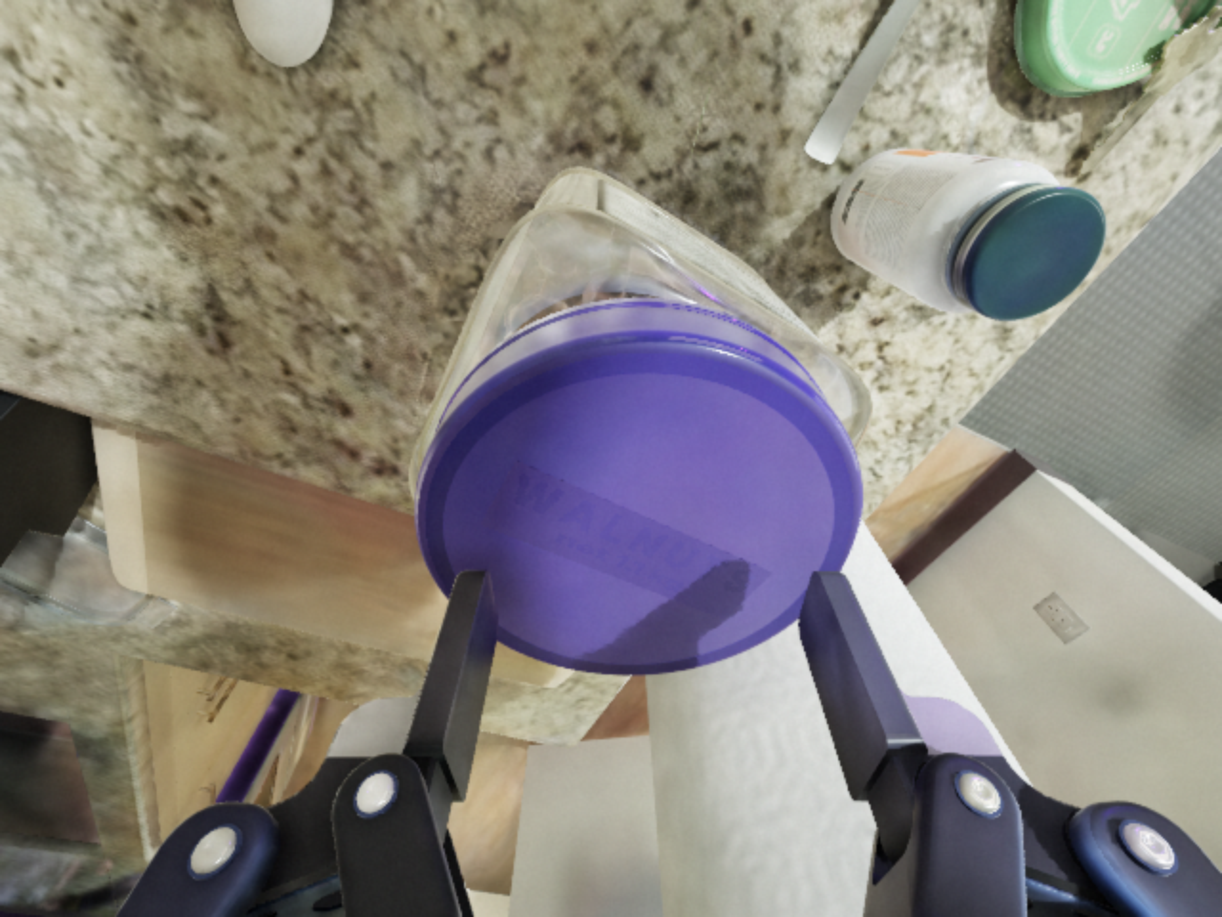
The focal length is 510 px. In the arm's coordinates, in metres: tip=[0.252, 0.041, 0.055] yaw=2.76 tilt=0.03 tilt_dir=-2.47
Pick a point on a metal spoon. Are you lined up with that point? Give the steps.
Metal spoon: pixel (896, 21)
Spot straight below the gripper: (646, 544)
Offset right in the picture ≈ 0.106 m
Offset up in the picture ≈ 0.121 m
Picture right, in the arm's axes = (cos(yaw), sin(yaw)) = (cos(2.76), sin(2.76)) = (-0.928, 0.372)
Picture up, in the arm's axes = (-sin(yaw), cos(yaw)) = (-0.372, -0.928)
Move = offset right × picture right + offset up × picture up = 0.106 × (-0.928, 0.372) + 0.121 × (-0.372, -0.928) = (-0.143, -0.073) m
Target = tip + move = (0.252, 0.041) + (-0.143, -0.073) = (0.109, -0.032) m
Length of the move = √((-0.143)² + (-0.073)²) = 0.161 m
Lined up (within 0.02 m)? 0.161 ≥ 0.02, so no
